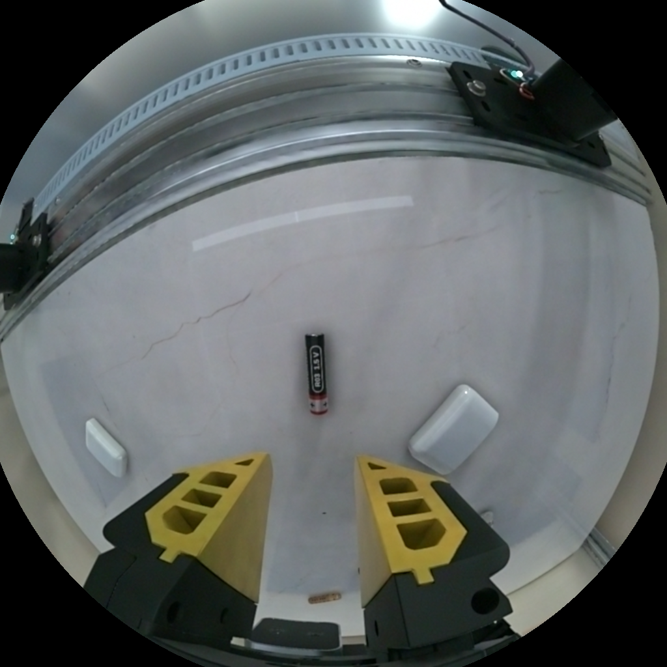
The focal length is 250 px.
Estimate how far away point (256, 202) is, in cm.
12.0
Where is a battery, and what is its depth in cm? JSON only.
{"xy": [315, 343], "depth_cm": 12.1}
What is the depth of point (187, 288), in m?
0.13
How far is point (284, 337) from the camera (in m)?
0.13
